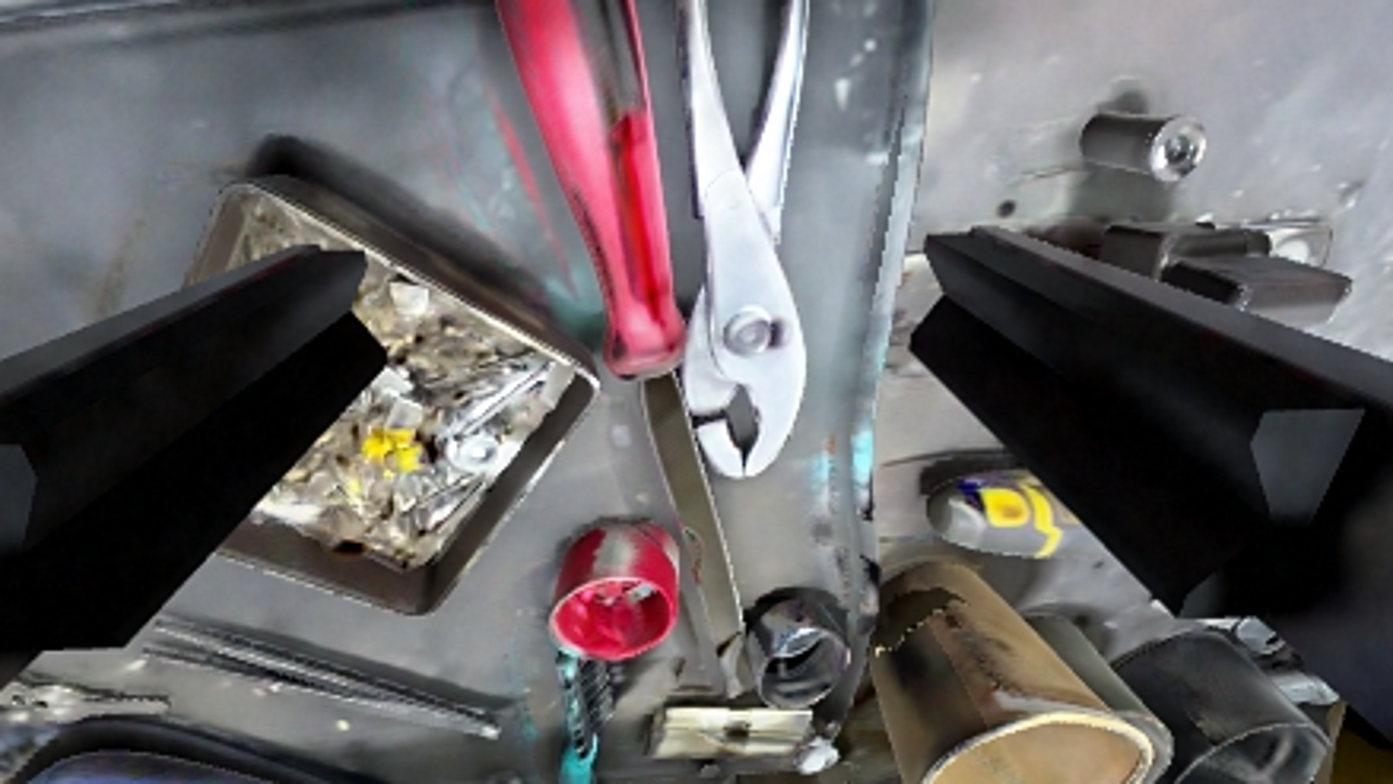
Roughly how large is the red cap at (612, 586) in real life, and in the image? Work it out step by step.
True span ≈ 4.7 cm
Opposite edges: (612, 523), (612, 660)
Span in pixels = 660 − 523 = 137 px
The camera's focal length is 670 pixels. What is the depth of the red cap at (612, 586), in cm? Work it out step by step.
Depth = focal length × true span / span in pixels = 670 × 4.7 / 137 = 23.0 cm
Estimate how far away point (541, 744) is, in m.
0.29
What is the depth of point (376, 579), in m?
0.21
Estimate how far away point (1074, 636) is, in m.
0.28
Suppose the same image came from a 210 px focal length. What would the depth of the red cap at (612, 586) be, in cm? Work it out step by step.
Depth = focal length × true span / span in pixels = 210 × 4.7 / 137 = 7.2 cm
